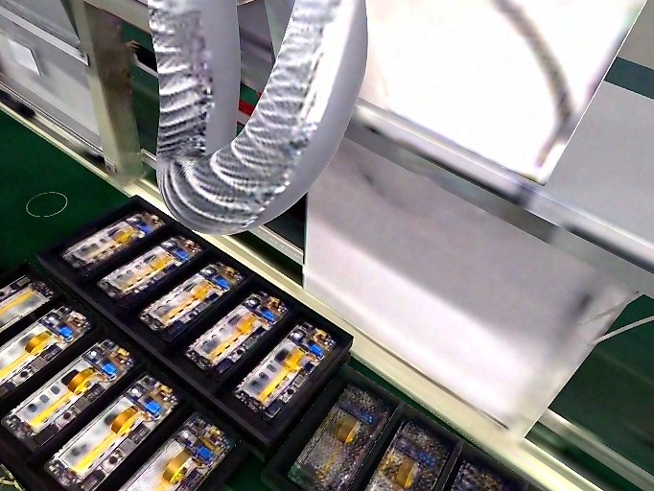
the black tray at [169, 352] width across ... 19.9 cm
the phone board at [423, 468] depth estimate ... 65.4 cm
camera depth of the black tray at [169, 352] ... 68.6 cm
